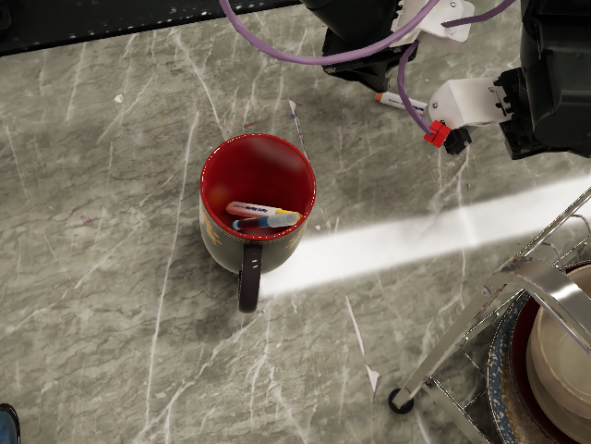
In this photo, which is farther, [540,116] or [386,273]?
[386,273]

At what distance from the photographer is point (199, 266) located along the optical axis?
4.093ft

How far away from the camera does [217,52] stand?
1341 millimetres

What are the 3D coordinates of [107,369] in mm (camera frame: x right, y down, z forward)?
(-178, 139, 1199)

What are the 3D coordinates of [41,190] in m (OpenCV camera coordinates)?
(-0.253, -0.032, 1.262)

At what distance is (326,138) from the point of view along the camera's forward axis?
4.315 feet

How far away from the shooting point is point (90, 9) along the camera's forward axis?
4.401 feet

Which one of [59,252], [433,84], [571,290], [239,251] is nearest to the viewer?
[571,290]

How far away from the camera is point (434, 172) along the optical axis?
1.312 metres

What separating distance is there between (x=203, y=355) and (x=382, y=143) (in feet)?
0.965

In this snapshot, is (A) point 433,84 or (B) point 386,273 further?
(A) point 433,84

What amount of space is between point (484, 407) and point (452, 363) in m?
0.052

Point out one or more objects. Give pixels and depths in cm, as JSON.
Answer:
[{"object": "clear pen cap", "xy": [292, 216], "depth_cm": 113.5}, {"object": "white pen", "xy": [263, 211], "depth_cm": 120.3}, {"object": "metal dish rack", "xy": [400, 401], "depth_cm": 118.4}, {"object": "blue rollerball pen", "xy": [240, 225], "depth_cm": 123.6}]

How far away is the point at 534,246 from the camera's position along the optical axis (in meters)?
0.878

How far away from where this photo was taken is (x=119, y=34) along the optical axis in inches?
52.92

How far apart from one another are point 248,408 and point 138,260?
182mm

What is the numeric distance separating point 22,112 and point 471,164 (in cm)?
46.5

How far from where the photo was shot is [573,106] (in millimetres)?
1007
